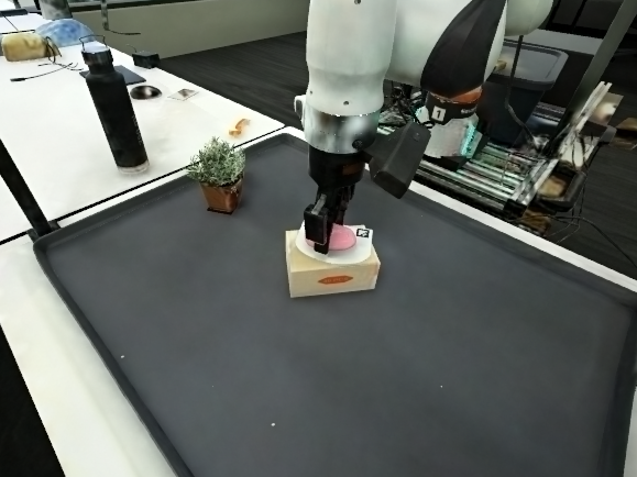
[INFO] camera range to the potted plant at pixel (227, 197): 0.64 m
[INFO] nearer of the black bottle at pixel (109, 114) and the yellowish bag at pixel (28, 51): the black bottle
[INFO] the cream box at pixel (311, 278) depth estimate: 0.52 m
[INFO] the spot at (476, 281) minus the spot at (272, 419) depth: 0.17 m
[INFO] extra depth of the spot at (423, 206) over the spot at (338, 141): 0.35 m
